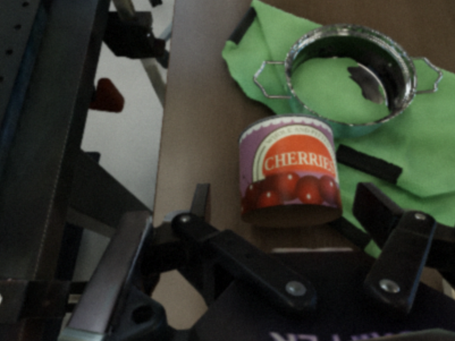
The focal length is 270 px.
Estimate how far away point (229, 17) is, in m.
0.286
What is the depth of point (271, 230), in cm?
20.6
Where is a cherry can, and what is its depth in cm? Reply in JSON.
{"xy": [286, 172], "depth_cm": 15.3}
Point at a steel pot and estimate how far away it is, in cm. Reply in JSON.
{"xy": [328, 43], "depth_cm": 24.1}
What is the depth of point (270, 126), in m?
0.165
